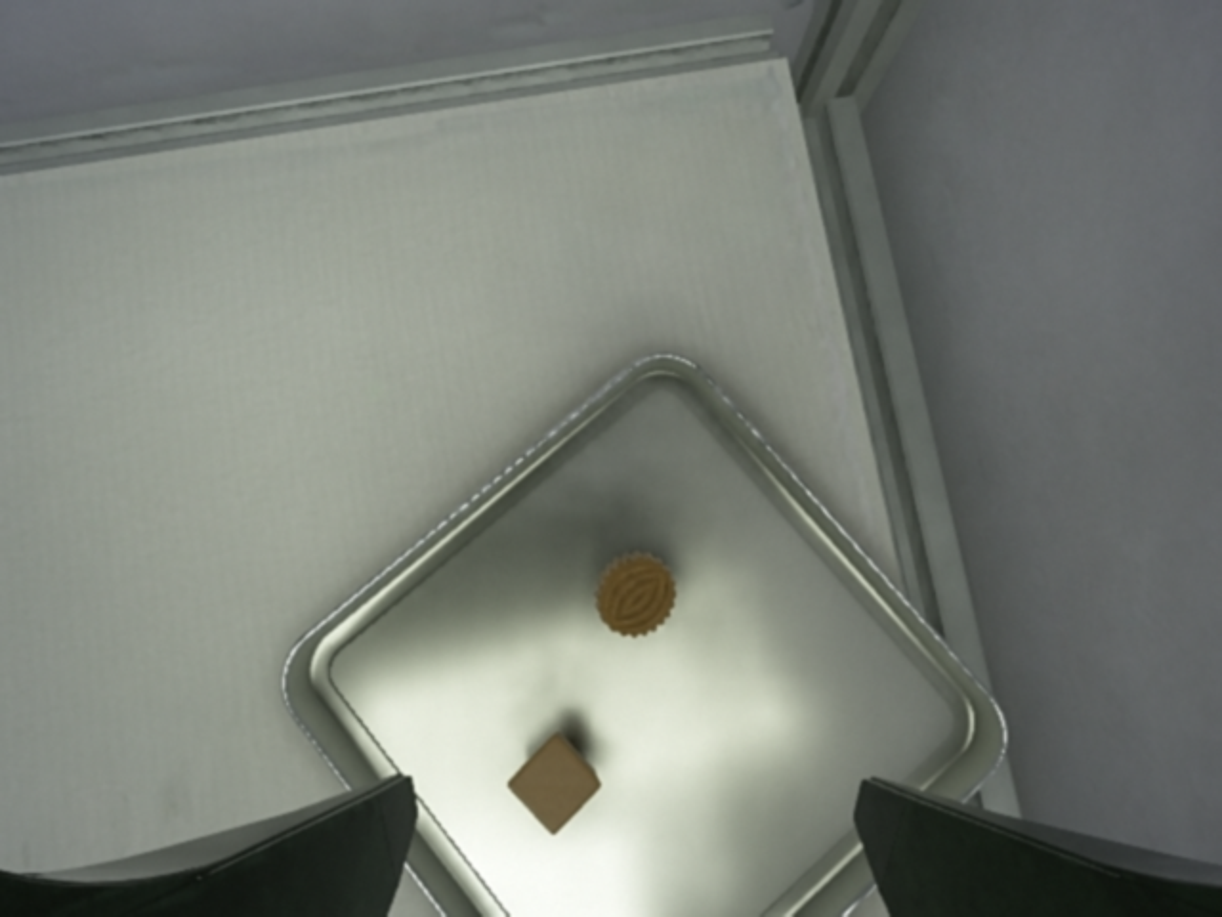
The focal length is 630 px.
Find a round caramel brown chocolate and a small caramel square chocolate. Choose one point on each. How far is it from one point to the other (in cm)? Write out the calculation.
Round caramel brown chocolate: pixel (648, 587), depth ≈ 20.4 cm
Small caramel square chocolate: pixel (552, 782), depth ≈ 20.2 cm
Offset in the image plane ≈ 6.9 cm
Depth offset = 20.4 − 20.2 = 0.2 cm
Distance = √(offset in the image plane² + depth offset²) = √(6.9² + 0.2²) = 6.9 cm
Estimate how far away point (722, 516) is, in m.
0.230
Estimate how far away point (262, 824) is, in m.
0.082
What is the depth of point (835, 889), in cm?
21.0
